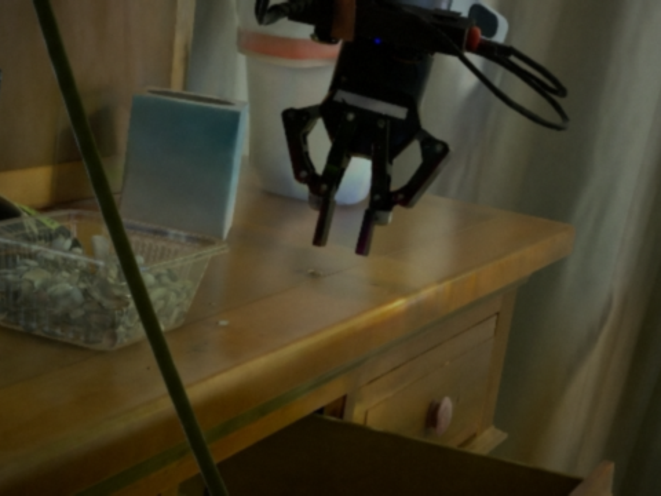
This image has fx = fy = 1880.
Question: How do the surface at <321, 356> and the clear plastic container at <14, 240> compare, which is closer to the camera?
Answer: clear plastic container at <14, 240>

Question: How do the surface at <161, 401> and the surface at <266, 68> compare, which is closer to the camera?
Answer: surface at <161, 401>

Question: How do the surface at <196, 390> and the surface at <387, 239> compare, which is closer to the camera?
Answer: surface at <196, 390>

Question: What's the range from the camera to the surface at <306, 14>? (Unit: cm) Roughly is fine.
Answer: 137

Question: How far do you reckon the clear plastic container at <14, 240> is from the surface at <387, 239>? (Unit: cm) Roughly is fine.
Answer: 79

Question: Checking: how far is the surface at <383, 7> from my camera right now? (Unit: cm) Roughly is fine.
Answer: 136

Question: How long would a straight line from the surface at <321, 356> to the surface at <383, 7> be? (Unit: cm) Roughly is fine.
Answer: 31

